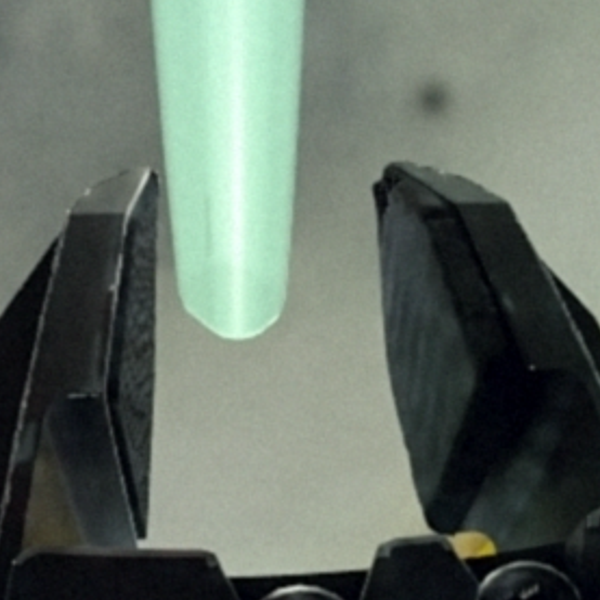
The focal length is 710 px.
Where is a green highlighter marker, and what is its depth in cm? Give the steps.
Location: (215, 172)
Edges: (165, 146), (296, 146)
Apparent size = 296 - 165 = 131 px
Real size: about 2.2 cm
Depth = focal length * real size / apparent size = 710 * 2.2 / 131 = 11.9 cm
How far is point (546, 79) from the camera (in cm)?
18.0
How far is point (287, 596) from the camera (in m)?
0.027
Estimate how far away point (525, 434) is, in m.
0.060
